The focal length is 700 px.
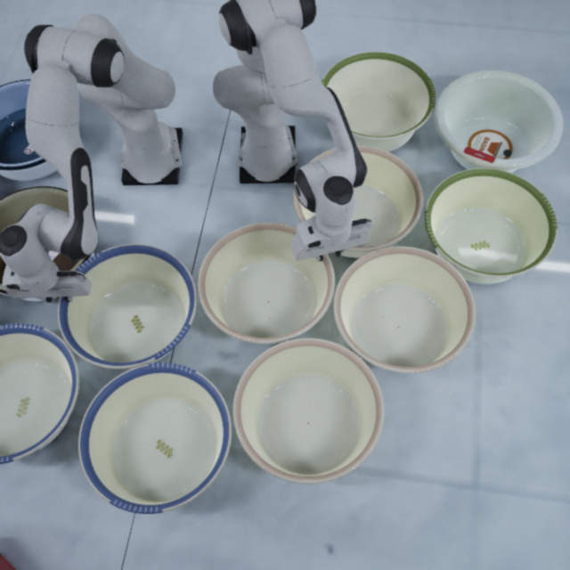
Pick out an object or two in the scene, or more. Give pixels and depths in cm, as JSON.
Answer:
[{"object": "blue rimmed cream basin", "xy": [117, 327], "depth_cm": 193.7}, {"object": "green rimmed cream basin", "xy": [484, 226], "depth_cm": 205.8}, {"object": "white basin", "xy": [468, 109], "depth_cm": 221.2}, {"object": "pink rimmed cream basin", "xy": [237, 287], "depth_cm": 198.7}]

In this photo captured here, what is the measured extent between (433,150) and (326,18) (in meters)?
0.680

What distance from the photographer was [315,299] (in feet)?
6.393

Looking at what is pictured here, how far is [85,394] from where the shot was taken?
185.0 centimetres

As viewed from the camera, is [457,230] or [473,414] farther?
[457,230]

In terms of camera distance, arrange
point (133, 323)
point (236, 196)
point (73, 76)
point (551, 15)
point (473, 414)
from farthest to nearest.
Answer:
point (551, 15)
point (236, 196)
point (133, 323)
point (473, 414)
point (73, 76)

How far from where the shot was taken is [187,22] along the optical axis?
2.503 metres

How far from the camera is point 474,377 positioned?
72.62 inches

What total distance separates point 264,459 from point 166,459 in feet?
0.894

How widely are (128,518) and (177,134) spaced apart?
116.7 centimetres

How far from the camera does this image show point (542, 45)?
2.404m

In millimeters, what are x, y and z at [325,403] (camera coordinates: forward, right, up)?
(1816, 104, -306)

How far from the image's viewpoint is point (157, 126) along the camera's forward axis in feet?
6.585

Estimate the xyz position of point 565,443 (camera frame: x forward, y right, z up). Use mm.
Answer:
(1756, 700, -394)

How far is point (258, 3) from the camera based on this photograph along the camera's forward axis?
1.500 metres

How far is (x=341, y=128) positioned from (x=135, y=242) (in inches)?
29.85

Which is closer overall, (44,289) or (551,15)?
(44,289)

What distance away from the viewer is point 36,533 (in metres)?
1.686
